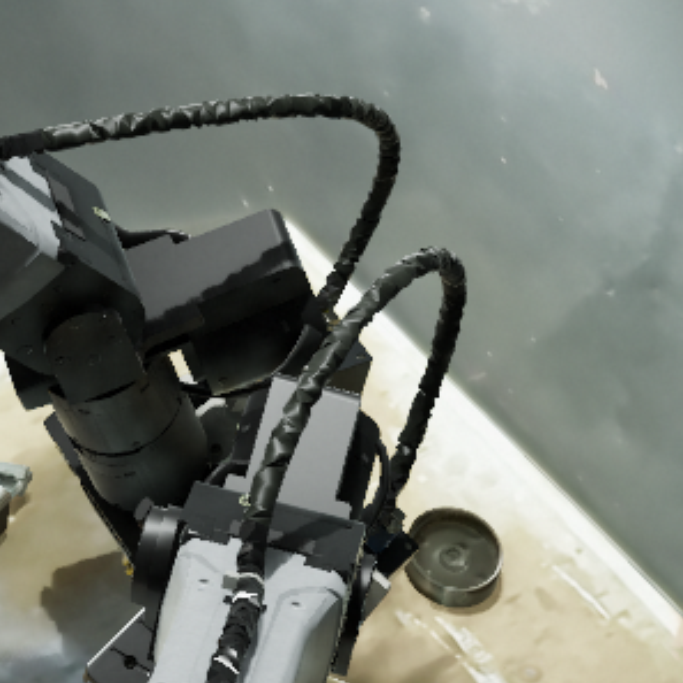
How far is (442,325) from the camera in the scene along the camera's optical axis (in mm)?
1364

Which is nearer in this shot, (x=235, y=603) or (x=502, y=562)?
(x=235, y=603)

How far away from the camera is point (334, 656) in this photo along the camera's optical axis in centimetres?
121.6

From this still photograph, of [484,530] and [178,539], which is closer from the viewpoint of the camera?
[178,539]

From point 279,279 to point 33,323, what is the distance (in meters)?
0.12

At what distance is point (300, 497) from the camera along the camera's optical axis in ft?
4.24

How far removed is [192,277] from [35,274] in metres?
0.10

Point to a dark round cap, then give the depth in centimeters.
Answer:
(472, 576), 168.1 centimeters

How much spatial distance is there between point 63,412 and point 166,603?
294mm

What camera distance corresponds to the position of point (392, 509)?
4.608ft

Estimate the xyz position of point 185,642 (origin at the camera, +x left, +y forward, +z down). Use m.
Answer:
(0.052, 1.112, 0.100)

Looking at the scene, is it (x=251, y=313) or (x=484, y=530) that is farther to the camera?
(x=484, y=530)

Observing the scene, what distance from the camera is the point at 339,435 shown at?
4.274 feet

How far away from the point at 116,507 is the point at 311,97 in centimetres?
24.0

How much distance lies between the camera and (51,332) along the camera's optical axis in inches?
54.82

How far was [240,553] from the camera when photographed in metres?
1.16

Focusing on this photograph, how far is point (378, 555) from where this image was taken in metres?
1.42

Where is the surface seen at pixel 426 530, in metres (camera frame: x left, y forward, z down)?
(-0.043, 1.697, 0.096)
